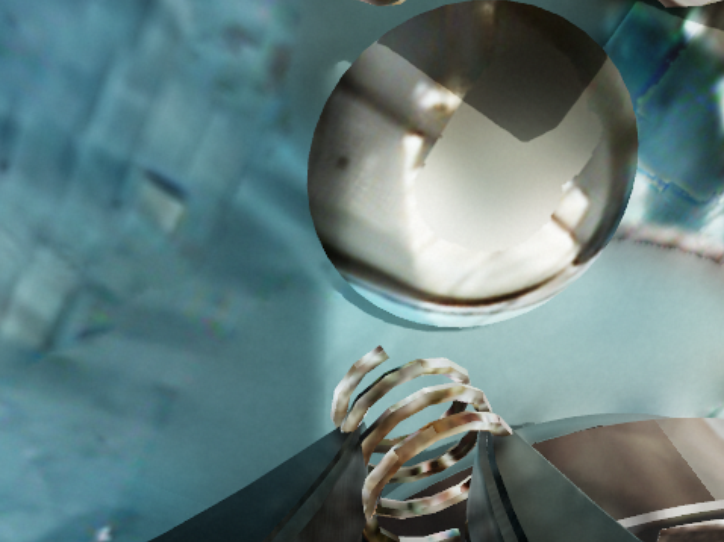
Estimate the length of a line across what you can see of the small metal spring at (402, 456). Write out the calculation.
Real size ≈ 2.3 cm
Edges: (365, 538), (447, 359)
Size in pixels = √((447 − 365)² + (538 − 359)²) = 197 px
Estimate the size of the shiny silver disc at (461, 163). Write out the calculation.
Real size ≈ 6.7 cm
Edges: (307, 163), (637, 163)
Size in pixels = 637 − 307 = 330 px
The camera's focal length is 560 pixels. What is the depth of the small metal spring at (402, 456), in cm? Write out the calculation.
Depth = focal length × real size / size in pixels = 560 × 2.3 / 197 = 6.5 cm
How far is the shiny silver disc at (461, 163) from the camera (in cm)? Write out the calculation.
Depth = focal length × real size / size in pixels = 560 × 6.7 / 330 = 11.4 cm
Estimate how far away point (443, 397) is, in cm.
6.5
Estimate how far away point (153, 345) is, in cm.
12.1
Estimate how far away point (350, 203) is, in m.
0.109
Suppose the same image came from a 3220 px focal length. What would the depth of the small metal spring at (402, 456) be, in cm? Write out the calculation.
Depth = focal length × real size / size in pixels = 3220 × 2.3 / 197 = 37.6 cm
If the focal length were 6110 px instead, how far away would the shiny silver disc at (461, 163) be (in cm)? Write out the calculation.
Depth = focal length × real size / size in pixels = 6110 × 6.7 / 330 = 124.1 cm
